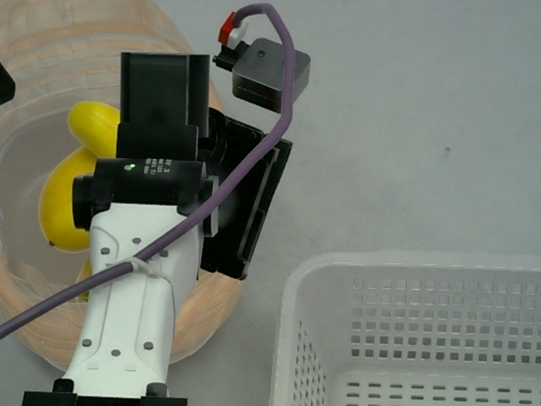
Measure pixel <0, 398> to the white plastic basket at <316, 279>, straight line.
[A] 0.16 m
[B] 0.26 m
[B]
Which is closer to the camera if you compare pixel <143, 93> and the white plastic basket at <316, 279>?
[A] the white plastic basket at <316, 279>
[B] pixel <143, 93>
[B]
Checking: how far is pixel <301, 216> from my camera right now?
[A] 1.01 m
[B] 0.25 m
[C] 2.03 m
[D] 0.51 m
[C]
